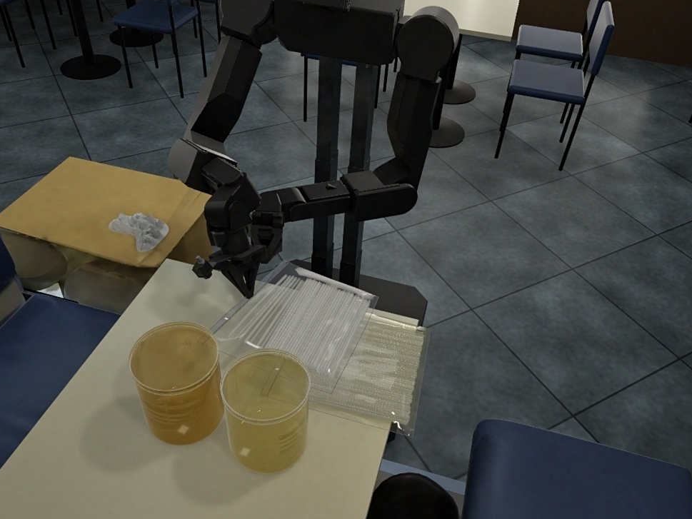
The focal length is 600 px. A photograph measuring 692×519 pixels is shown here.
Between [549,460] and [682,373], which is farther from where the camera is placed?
[682,373]

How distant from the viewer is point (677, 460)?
207.2 cm

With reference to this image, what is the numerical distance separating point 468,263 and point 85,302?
1.704 metres

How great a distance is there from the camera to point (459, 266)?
2.775 metres

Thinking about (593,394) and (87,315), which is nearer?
(87,315)

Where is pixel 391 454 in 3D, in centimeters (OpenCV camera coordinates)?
(15.6, 66.3, 202.5)

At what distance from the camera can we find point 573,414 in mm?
2192

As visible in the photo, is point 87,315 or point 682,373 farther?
point 682,373

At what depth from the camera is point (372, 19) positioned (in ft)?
4.032

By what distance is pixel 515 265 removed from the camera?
2805mm

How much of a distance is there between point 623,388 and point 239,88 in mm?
1847

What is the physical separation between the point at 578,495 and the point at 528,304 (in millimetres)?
1350

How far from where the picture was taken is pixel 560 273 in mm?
2782

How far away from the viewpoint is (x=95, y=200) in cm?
200.7

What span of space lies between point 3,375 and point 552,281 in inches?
86.71

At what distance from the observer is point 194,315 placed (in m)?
1.261

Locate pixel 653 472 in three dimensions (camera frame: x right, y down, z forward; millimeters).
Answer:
(717, 496, 1389)
